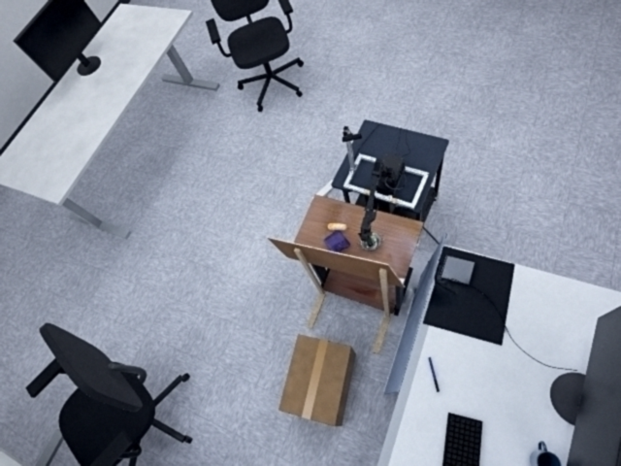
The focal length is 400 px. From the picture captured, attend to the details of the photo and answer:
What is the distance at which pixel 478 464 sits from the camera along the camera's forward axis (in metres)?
1.505

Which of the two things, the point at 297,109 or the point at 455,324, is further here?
the point at 297,109

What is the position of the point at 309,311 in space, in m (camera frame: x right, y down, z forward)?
(-0.010, 0.522, 2.647)

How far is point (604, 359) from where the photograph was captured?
1.349 metres

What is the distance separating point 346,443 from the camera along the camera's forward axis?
7.454ft

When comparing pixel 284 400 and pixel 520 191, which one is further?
pixel 520 191

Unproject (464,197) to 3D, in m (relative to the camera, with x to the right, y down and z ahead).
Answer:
(1.075, -0.248, 2.770)

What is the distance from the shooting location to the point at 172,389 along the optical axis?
2514mm

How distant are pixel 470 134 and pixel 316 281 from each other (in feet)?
5.426

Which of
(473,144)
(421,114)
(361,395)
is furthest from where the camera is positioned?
(421,114)

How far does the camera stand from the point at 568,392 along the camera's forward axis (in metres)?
1.546

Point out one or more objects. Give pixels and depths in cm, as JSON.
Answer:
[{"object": "desk mat", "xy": [459, 316], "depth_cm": 175.5}, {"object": "carton", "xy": [327, 386], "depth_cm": 215.5}, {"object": "grey rectangular box", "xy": [452, 265], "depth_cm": 184.0}, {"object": "purple cloth", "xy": [334, 241], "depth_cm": 202.6}, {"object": "keyboard", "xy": [461, 454], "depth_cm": 152.3}]

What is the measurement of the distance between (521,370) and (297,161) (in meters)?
2.167

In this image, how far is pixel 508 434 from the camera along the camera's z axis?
5.042 ft

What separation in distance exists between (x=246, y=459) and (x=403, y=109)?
8.965ft

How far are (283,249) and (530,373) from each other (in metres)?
1.243

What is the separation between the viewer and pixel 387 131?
7.629 feet

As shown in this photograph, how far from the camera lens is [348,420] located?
2.319 meters
